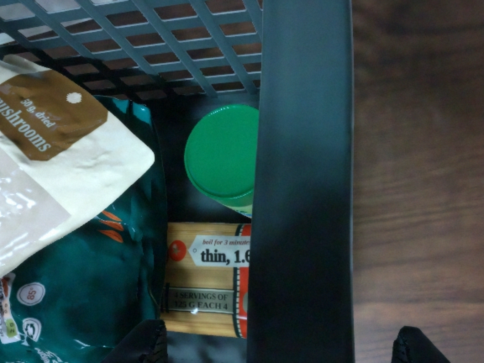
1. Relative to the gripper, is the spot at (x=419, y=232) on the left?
Nope.
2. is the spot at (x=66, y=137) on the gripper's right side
Nope.
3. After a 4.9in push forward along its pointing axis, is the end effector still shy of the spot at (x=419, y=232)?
Yep.
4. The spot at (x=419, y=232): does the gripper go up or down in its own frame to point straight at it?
Move down.
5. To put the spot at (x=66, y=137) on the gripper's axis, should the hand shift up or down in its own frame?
Move the gripper down.
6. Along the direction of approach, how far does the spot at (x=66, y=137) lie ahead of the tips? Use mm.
190mm in the pointing direction.
